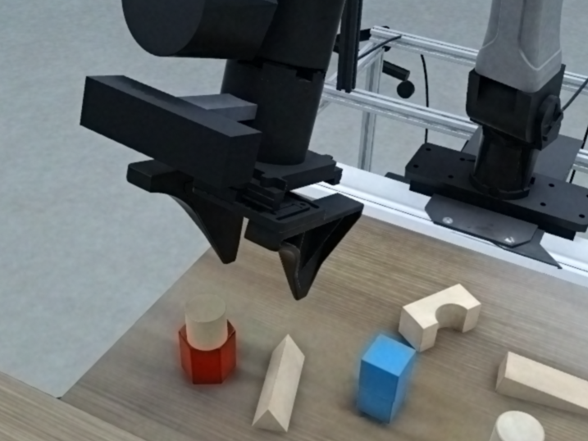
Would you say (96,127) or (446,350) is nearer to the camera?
(96,127)

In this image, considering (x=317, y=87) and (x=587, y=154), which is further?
(x=587, y=154)

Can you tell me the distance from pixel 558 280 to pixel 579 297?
27mm

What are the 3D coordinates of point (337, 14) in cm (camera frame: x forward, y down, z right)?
(40.2, -11.1, 2.4)

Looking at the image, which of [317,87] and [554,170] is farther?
[554,170]

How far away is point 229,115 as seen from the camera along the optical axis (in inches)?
15.21

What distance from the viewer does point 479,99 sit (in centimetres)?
70.2

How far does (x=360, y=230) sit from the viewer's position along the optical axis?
73.0 cm

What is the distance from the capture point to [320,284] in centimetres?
66.5

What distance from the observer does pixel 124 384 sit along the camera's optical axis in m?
0.57

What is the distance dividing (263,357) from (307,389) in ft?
0.16

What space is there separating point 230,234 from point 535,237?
0.37 meters

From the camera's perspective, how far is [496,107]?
2.272 ft

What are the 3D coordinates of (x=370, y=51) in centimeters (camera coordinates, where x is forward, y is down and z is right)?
(107.5, -24.4, 11.0)

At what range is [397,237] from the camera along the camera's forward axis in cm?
72.4

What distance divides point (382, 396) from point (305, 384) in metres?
0.07

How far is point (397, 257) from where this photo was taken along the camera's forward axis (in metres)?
0.70
